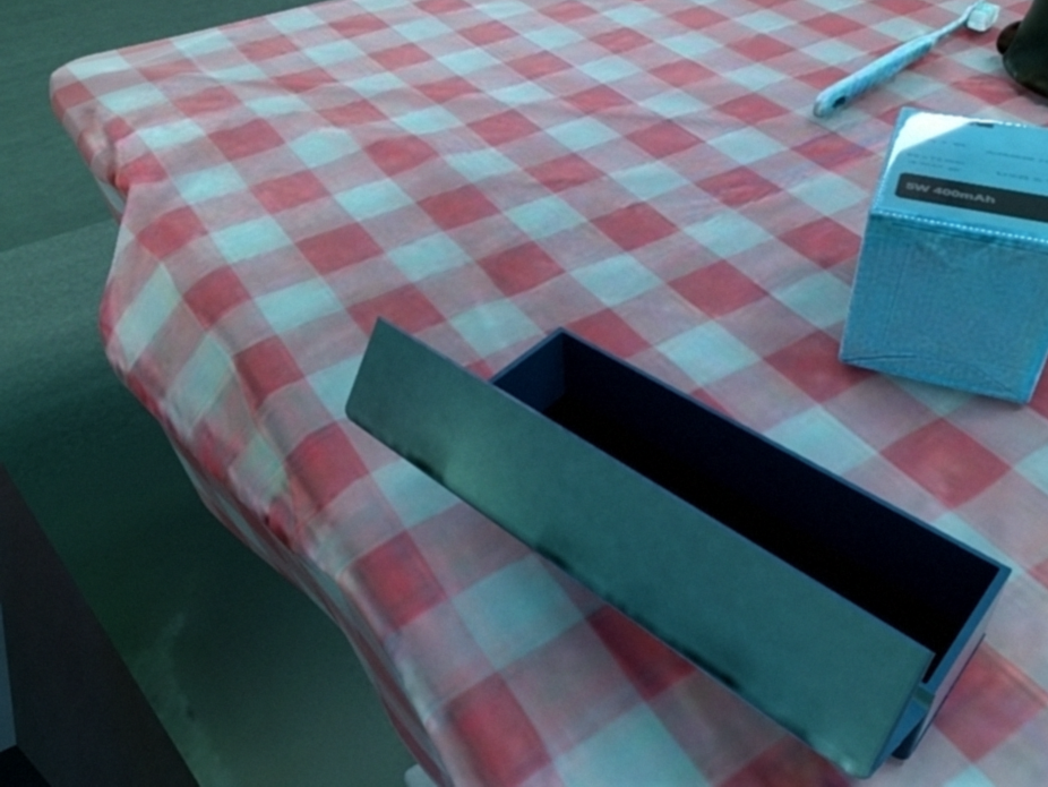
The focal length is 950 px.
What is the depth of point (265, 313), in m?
0.400
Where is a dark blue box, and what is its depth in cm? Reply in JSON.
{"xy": [642, 478], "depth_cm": 21.3}
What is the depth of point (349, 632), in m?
0.346
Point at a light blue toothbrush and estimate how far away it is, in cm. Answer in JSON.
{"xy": [982, 14], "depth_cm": 58.7}
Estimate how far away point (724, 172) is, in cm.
47.9
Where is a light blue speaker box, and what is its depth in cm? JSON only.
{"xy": [989, 219], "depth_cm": 31.4}
